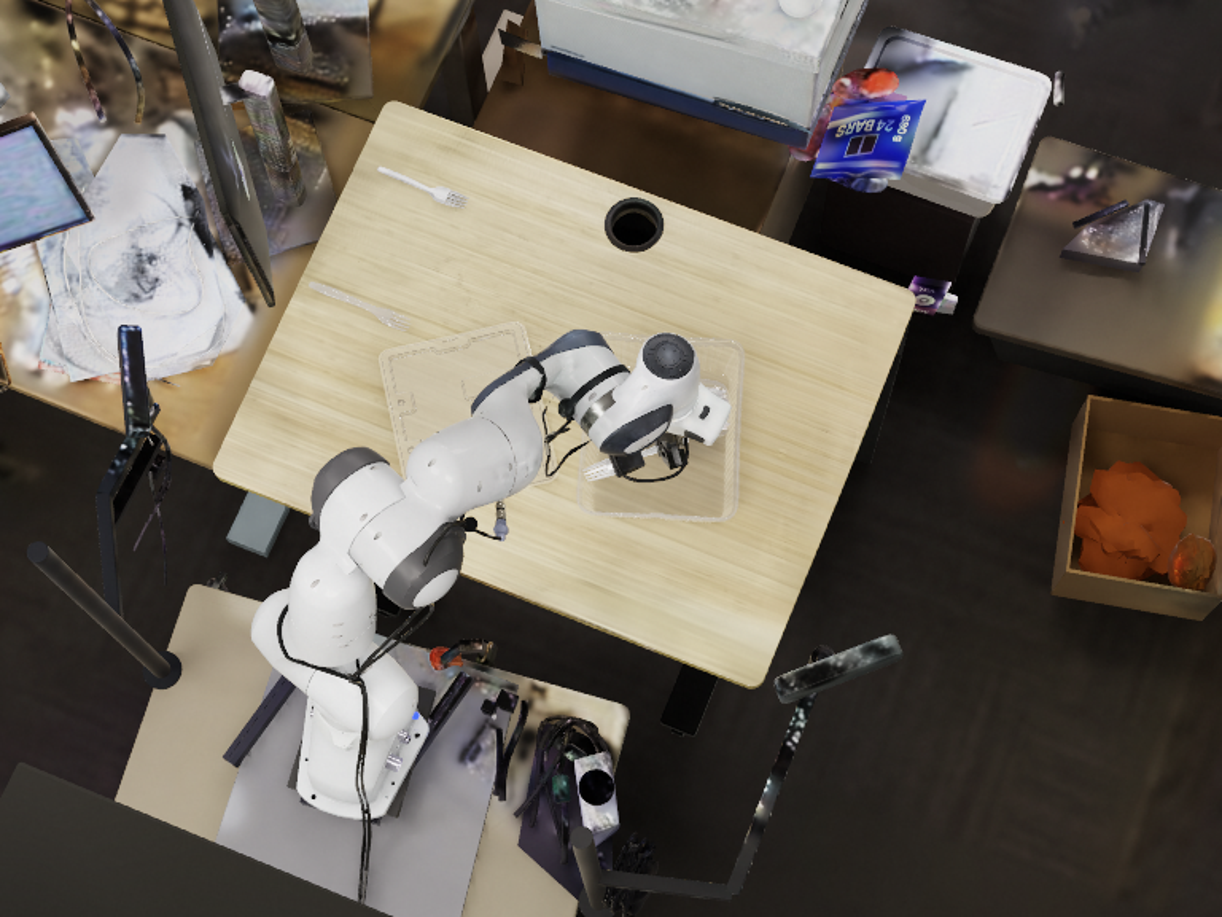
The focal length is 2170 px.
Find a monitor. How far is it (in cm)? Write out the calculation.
Pixel: (288, 172)
Edges: (197, 159), (314, 127)
Apparent size = √((314 - 197)² + (159 - 127)²) = 121 px
Real size ≈ 20.4 cm
Distance = focal length · real size / apparent size = 2170 · 20.4 / 121 = 365.9 cm
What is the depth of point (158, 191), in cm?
364.3
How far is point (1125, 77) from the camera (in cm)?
447.1
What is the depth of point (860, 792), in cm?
403.0
